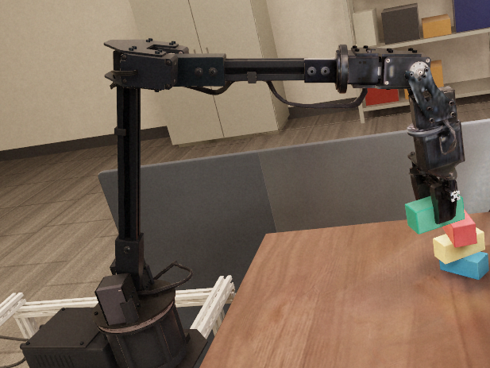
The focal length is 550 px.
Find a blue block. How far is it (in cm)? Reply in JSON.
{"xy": [468, 266], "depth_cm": 72.3}
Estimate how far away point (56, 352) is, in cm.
67.7
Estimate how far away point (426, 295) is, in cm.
71.5
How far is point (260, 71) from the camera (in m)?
0.56
